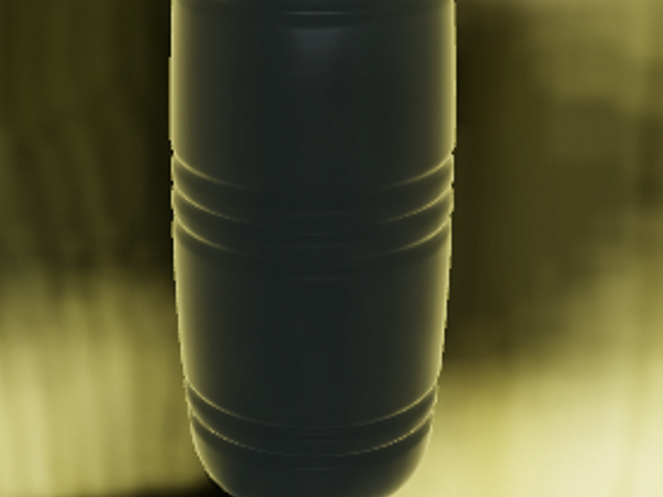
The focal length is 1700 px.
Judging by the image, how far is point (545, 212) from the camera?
226 millimetres

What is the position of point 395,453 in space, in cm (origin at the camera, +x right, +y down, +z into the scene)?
(0.8, 2.5, 20.7)

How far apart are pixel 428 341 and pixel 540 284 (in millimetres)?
31

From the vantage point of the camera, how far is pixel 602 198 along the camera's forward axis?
22.6 centimetres

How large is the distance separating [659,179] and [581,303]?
2.0 cm

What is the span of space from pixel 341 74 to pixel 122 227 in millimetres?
53

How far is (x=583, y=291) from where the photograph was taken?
0.756ft

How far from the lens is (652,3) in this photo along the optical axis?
0.218m

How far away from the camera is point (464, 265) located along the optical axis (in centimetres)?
22.8

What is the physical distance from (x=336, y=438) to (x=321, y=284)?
0.021m

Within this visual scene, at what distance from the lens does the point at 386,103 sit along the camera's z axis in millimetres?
186

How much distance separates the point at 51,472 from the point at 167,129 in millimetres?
52

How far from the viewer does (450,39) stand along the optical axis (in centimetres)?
19.3

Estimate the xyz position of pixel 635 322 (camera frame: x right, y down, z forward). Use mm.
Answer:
(41, 10, 232)

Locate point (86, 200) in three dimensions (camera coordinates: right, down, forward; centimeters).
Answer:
(-3.2, -0.6, 22.2)

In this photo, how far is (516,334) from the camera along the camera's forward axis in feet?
0.761

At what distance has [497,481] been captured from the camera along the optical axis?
0.785ft
